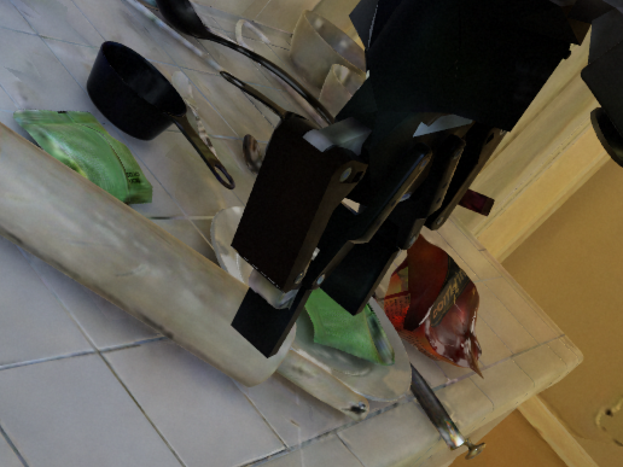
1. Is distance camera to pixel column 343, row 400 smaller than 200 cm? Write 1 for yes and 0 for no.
1
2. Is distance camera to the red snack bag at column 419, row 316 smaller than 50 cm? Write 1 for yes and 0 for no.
0
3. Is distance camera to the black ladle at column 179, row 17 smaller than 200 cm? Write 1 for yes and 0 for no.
1
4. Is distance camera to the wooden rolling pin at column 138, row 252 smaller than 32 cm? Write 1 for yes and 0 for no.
0
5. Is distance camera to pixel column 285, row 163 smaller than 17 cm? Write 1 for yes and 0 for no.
0
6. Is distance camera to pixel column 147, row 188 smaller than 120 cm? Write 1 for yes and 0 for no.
1
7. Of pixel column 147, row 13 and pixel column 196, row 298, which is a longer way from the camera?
Pixel column 147, row 13
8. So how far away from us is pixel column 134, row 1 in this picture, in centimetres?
117.6 cm
